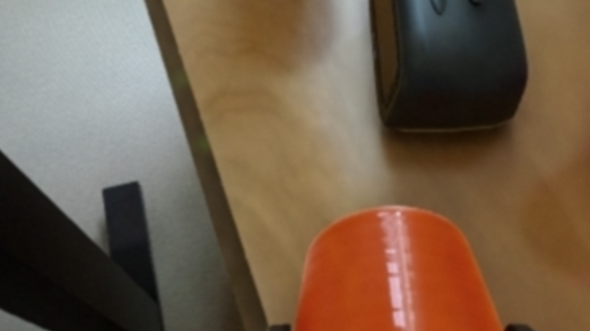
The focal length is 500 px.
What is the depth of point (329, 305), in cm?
14.2
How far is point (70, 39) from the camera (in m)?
1.279
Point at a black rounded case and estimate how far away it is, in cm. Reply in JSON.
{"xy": [420, 23], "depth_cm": 21.5}
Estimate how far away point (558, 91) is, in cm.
25.2
